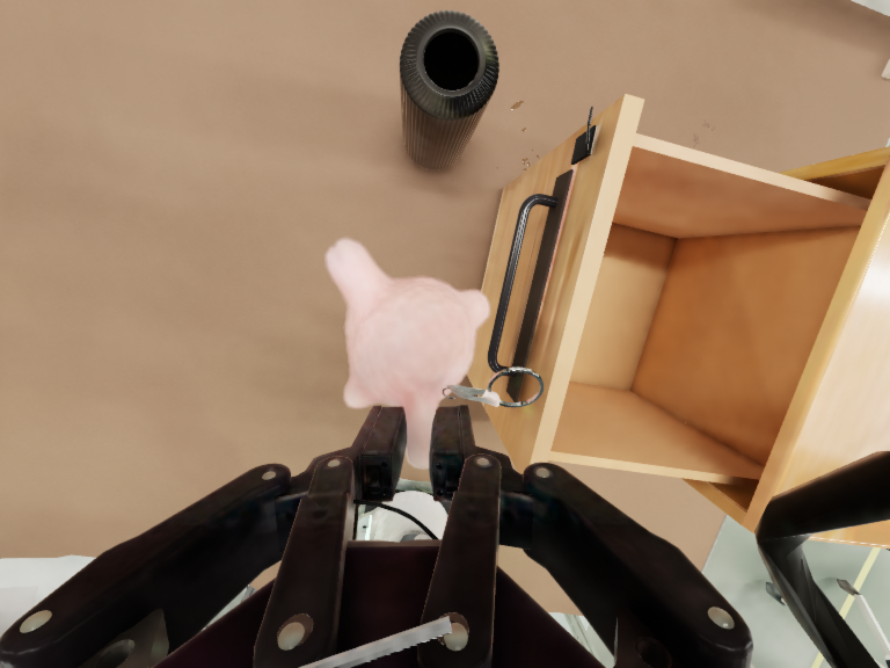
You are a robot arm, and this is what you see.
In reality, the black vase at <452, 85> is 92 millimetres wide.
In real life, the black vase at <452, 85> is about 179 millimetres long.
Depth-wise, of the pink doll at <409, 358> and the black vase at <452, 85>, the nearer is the pink doll.
